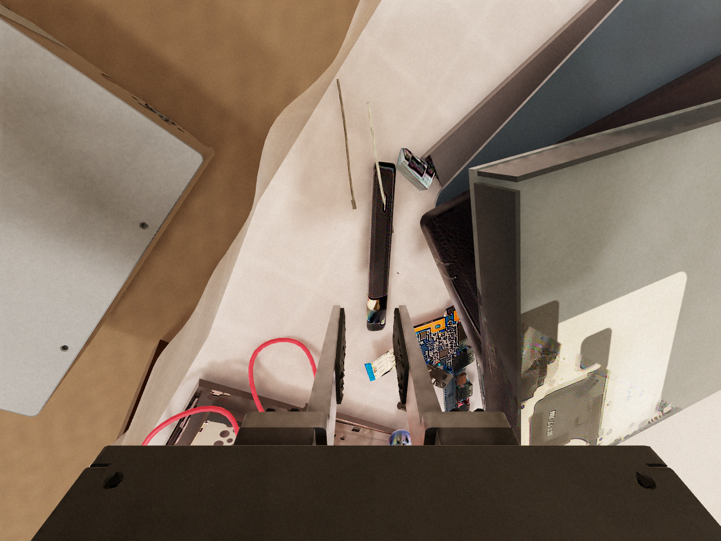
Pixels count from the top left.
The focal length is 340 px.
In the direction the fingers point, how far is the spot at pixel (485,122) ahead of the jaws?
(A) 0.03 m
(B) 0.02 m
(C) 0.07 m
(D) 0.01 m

C

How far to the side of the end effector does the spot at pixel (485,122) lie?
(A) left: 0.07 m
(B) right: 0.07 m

B

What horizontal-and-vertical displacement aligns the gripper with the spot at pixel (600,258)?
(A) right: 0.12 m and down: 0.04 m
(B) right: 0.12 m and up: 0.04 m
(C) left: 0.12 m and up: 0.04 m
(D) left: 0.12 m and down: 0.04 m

B

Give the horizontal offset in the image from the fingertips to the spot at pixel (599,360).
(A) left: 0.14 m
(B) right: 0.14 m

B

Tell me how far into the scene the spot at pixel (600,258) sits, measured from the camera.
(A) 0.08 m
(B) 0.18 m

B

